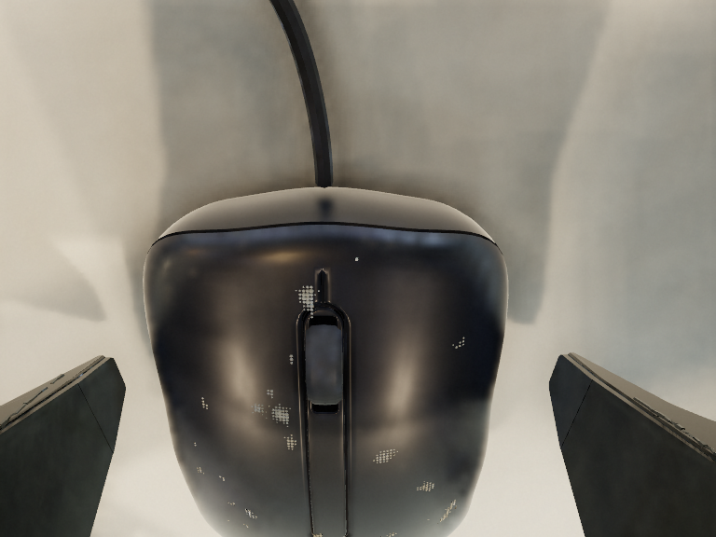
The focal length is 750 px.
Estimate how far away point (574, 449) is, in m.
0.138
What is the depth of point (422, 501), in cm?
14.5
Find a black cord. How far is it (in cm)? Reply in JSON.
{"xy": [315, 104], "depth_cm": 11.2}
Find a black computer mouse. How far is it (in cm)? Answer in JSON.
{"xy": [397, 312], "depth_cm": 12.1}
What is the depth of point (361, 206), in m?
0.120
